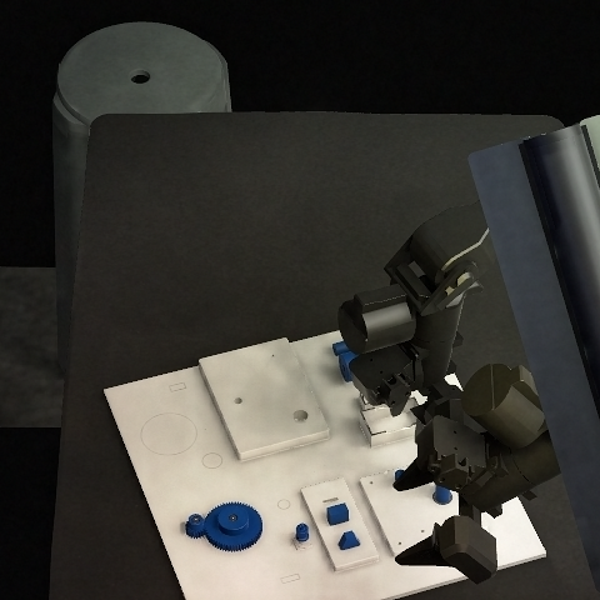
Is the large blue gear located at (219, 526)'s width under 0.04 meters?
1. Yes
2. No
2
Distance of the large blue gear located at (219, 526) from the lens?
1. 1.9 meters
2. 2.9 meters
2
